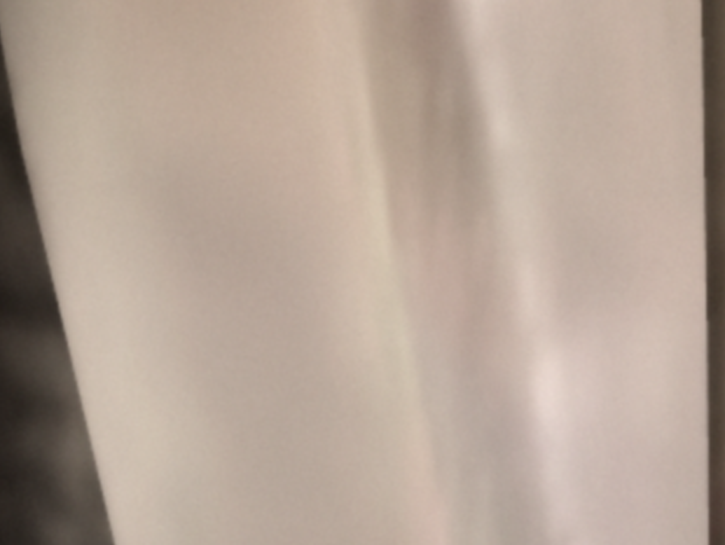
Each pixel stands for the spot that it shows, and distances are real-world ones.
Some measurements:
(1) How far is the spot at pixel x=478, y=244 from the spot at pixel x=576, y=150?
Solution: 14 millimetres
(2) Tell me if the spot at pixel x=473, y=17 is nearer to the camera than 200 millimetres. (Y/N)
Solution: Y
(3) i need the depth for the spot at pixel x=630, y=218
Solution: 131 millimetres
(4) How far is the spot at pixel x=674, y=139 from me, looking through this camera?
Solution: 128 millimetres
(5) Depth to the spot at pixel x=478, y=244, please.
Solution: 132 millimetres
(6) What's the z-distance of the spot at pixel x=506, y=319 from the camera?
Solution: 135 millimetres
